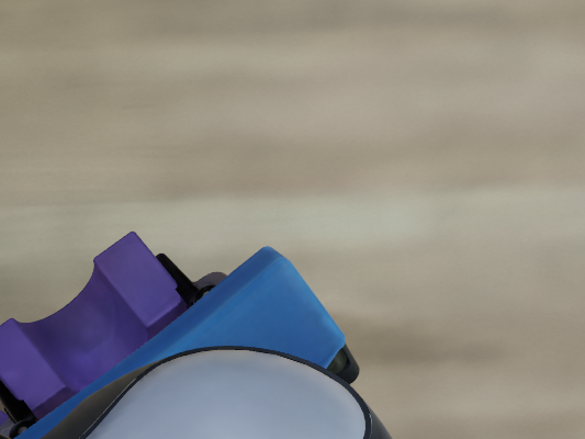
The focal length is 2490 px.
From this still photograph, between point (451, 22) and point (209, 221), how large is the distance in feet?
0.482

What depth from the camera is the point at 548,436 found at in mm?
1059

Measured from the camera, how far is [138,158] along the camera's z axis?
109.2 cm

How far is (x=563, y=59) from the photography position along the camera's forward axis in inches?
44.20

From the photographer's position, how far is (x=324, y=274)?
1.079 meters

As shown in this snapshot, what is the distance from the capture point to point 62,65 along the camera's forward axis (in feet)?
3.627

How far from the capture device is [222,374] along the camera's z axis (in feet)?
2.222

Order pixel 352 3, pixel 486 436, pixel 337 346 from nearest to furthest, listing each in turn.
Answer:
pixel 337 346 → pixel 486 436 → pixel 352 3

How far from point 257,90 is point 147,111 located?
50 millimetres

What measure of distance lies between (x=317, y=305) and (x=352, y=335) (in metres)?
0.270

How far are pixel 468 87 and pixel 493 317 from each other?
109mm

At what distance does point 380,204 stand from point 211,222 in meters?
0.075

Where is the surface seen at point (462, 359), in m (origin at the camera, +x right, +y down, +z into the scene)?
(0.073, 0.060, 1.069)

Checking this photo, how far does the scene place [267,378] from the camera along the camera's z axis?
67.8cm

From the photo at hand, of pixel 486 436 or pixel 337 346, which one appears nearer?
pixel 337 346

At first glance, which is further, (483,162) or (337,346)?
(483,162)

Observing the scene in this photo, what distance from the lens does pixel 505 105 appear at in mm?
1113

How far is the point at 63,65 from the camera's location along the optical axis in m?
1.105

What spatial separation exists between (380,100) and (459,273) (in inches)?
3.46

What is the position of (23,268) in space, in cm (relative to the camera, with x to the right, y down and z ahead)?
(-11.6, 2.1, 107.1)

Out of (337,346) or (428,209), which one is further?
(428,209)

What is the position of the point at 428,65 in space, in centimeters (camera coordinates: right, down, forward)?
(6.1, -6.9, 111.7)

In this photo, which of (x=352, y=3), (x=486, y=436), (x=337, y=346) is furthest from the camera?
(x=352, y=3)
